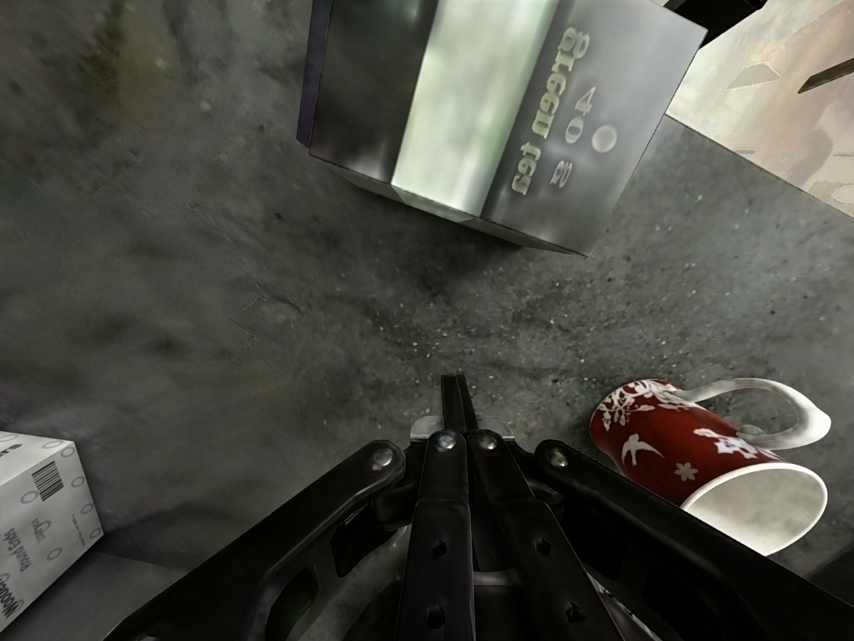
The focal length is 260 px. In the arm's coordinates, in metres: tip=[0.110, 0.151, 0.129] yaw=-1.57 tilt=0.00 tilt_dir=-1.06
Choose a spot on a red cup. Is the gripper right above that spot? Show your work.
Red cup: at (742, 501)
Where the gripper would land: (440, 320)
Error right in the image ≈ 0.229 m
Error up in the image ≈ -0.124 m
Image right, in the arm's axes = (cos(yaw), sin(yaw)) = (cos(-1.57), sin(-1.57)) = (0.001, -1.000)
Image up, in the arm's axes = (-sin(yaw), cos(yaw)) = (1.000, 0.001)
Move = error right * image right + error up * image up = 0.229 * (0.001, -1.000) + (-0.124) * (1.000, 0.001) = (-0.124, -0.229) m
Goal = tip + move = (0.110, 0.151) + (-0.124, -0.229) = (-0.014, -0.078) m
Length of the move = sqrt((-0.124)^2 + (-0.229)^2) = 0.260 m
Lined up (within 0.02 m)? 0.260 >= 0.02, so no
